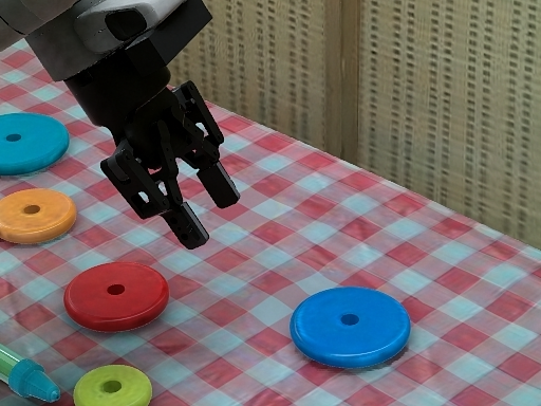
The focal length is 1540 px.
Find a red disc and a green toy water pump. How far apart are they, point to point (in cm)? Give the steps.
Red disc: at (137, 289), depth ≈ 143.0 cm
Green toy water pump: at (26, 371), depth ≈ 131.0 cm
Difference in the image plane ≈ 10.5 cm
Depth difference = 143.0 − 131.0 = 12.0 cm
Total distance = √(difference in the image plane² + depth difference²) = √(10.5² + 12.0²) = 15.9 cm
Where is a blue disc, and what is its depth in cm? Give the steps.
Location: (369, 325)
Opposite edges: (289, 327), (411, 327)
Apparent size = 411 − 289 = 122 px
Real size ≈ 10.8 cm
Depth = focal length × real size ÷ apparent size = 1540 × 10.8 ÷ 122 = 136.3 cm
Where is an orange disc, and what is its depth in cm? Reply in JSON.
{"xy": [20, 213], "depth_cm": 154.7}
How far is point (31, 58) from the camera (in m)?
1.860
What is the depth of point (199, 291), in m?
1.454
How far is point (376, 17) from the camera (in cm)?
195.4
